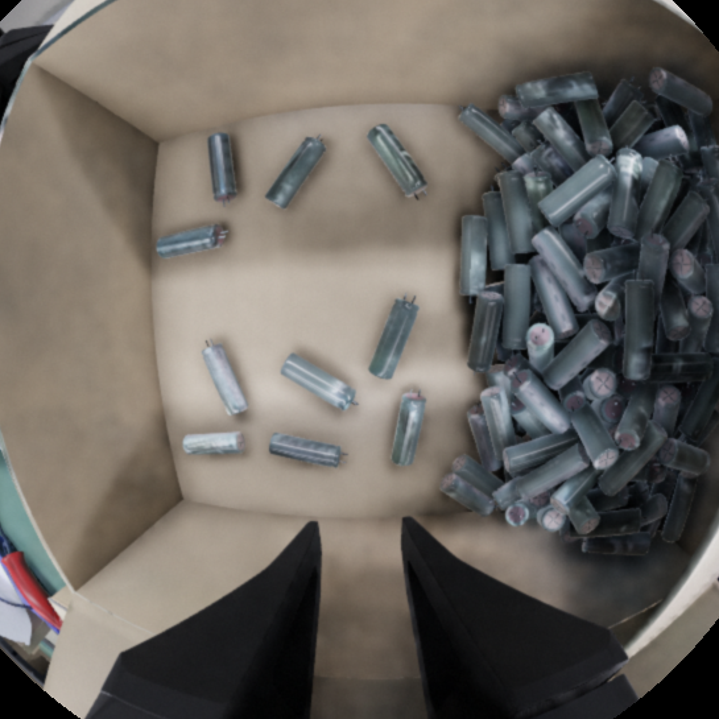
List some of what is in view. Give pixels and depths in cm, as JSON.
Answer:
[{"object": "capacitor", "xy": [410, 426], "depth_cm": 16.8}]

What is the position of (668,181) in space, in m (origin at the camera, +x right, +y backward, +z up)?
(0.129, -0.074, 0.069)

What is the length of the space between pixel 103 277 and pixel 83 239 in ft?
0.08

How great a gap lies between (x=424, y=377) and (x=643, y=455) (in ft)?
0.41

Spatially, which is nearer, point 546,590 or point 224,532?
point 546,590

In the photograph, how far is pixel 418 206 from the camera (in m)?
0.15

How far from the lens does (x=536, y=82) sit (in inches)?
3.72

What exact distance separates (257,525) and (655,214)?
27.3cm

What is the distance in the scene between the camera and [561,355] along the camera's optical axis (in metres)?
0.13

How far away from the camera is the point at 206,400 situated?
0.607 feet

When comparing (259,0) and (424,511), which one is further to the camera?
(424,511)

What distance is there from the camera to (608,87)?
0.09 metres

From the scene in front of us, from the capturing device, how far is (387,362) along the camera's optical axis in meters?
0.16

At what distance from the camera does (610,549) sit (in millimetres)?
116

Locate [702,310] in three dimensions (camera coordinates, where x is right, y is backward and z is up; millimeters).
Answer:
(148, -81, 16)

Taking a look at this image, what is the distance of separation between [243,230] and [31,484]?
6.68 inches

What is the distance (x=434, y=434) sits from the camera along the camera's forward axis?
0.602 feet
